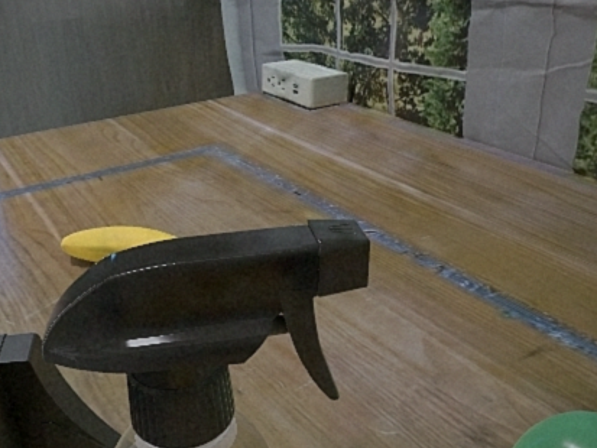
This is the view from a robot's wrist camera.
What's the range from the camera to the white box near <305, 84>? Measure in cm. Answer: 93.0 cm
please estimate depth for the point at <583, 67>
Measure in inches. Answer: 26.1 in
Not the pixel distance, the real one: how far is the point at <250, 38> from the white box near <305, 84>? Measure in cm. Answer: 20.7 cm
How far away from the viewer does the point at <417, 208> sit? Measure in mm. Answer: 618 mm
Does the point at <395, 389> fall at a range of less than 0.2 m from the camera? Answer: nope
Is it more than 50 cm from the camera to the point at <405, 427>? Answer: nope
